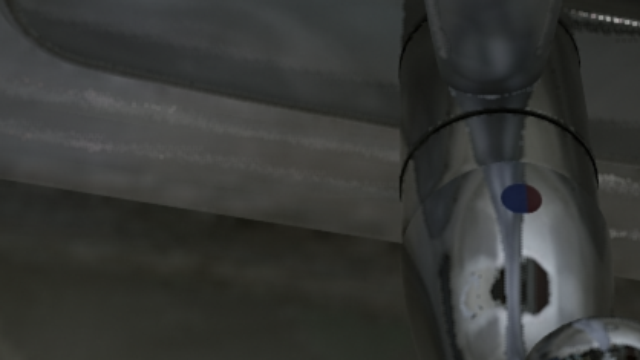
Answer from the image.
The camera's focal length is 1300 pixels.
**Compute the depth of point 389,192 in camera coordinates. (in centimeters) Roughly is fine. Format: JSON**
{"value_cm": 37}

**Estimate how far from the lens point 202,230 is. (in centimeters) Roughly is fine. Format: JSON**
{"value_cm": 41}

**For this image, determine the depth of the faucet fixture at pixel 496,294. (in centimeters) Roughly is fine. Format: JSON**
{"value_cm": 24}

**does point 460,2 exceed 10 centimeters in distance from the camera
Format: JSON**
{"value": true}

